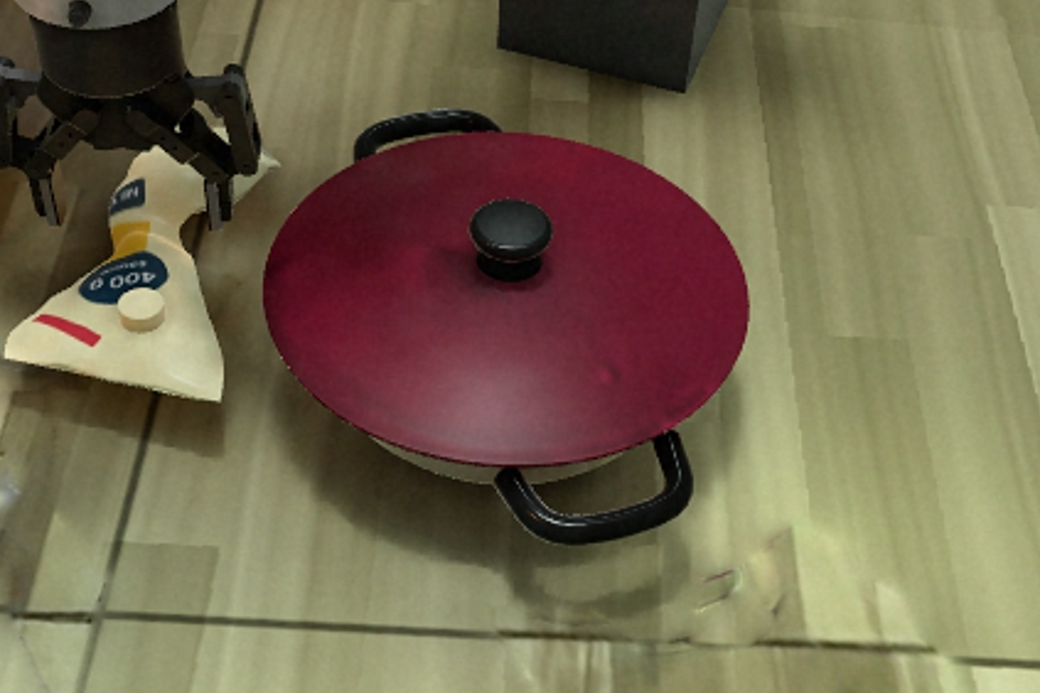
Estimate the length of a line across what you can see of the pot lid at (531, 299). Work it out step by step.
Physical size: about 26.4 cm
Edge pixels: (263, 299), (749, 299)
Size in pixels = 749 - 263 = 486 px
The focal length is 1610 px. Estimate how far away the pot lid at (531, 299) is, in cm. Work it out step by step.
Distance = focal length * physical size / size in pixels = 1610 * 26.4 / 486 = 87.5 cm
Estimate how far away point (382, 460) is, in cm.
87.8
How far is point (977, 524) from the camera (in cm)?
87.0
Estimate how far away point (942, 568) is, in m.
0.848
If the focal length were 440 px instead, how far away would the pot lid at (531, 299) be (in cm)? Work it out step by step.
Distance = focal length * physical size / size in pixels = 440 * 26.4 / 486 = 23.9 cm
